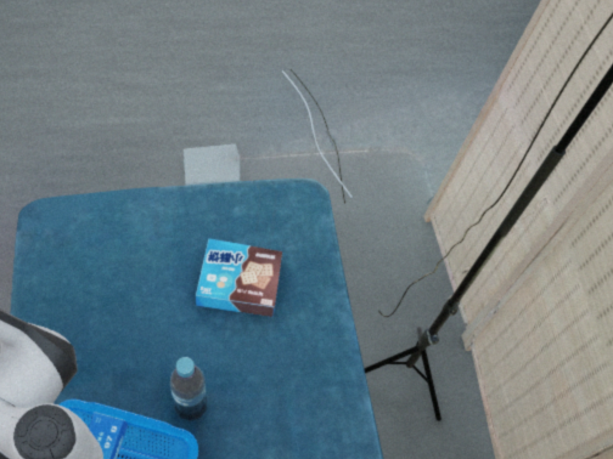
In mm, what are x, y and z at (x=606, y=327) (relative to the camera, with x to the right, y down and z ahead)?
(615, 203, 1430)

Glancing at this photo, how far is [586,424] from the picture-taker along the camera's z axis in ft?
4.946

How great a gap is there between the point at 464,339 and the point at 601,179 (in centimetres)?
90.9

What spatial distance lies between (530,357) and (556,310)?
0.191 metres

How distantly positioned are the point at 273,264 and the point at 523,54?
2.796 ft

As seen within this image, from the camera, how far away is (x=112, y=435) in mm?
1065

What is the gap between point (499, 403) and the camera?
195.7cm

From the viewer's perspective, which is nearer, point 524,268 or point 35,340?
point 35,340

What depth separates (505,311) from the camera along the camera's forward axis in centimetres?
190.7

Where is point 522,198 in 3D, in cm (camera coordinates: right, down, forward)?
(39.7, -5.7, 127.4)

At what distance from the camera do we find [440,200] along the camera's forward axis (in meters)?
2.298

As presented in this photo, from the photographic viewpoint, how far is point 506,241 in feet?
6.132

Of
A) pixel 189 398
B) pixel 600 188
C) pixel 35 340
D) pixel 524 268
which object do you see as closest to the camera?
pixel 35 340

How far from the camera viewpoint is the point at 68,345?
87.9 cm

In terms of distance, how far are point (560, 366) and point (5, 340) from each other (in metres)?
1.272

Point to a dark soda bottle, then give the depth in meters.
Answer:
(187, 411), 1.204 meters

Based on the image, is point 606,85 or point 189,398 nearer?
point 606,85

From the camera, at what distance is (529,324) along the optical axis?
1.765 m
